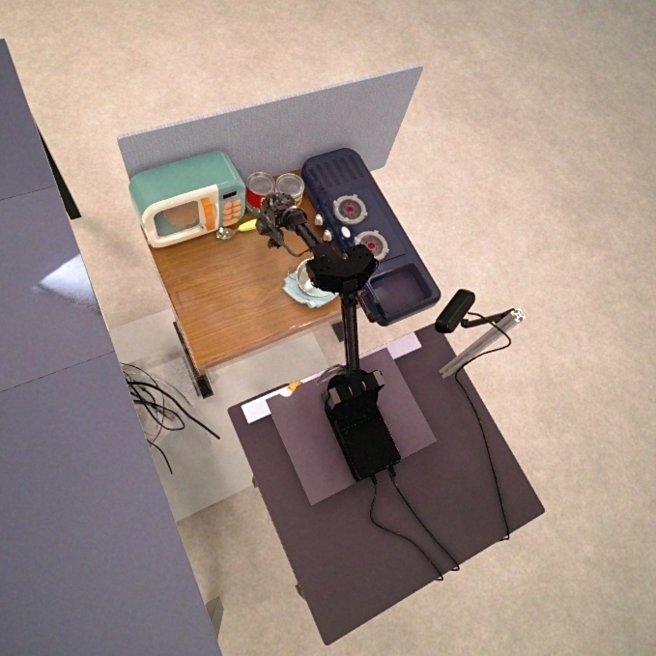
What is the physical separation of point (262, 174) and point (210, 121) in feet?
0.630

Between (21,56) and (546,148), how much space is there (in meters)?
2.362

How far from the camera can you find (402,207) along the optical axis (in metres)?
2.173

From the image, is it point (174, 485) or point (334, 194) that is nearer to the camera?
point (334, 194)

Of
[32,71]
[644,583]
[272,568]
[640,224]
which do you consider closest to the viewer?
[272,568]

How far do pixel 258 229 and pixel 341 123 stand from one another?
0.361 m

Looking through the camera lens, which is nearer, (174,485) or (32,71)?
(174,485)

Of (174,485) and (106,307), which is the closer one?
(174,485)

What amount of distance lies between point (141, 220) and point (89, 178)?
1.099 m

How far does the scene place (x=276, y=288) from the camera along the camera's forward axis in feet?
3.921

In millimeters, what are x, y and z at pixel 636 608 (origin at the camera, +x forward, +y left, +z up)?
(1729, -1017, -923)

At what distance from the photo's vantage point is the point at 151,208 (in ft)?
3.423

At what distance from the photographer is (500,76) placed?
8.410 feet

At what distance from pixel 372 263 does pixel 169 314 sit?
1195 mm

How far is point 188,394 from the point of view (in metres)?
1.751

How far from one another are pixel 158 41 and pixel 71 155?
72.0cm

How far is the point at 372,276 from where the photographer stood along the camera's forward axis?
46.98 inches

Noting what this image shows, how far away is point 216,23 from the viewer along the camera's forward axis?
2.393 meters

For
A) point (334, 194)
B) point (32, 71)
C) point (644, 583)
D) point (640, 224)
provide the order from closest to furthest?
point (334, 194) < point (644, 583) < point (32, 71) < point (640, 224)

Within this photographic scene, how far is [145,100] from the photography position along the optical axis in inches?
85.27

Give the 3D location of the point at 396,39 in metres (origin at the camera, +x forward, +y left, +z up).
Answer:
(2.545, -0.343, 1.446)

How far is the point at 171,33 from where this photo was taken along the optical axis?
2327 millimetres

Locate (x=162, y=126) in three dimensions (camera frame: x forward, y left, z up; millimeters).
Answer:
(1008, 325, 398)
